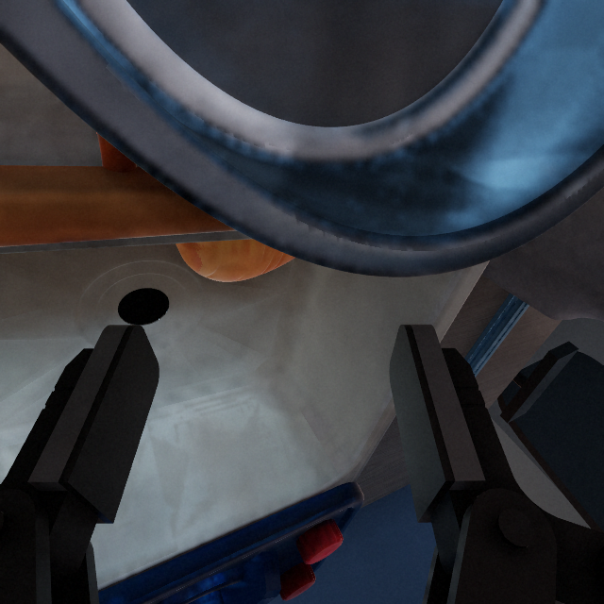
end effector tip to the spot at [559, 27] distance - 0.083 m
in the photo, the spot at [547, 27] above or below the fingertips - above
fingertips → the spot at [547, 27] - 0.083 m
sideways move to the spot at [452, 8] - right: 0.031 m
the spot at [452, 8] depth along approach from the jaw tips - 0.017 m
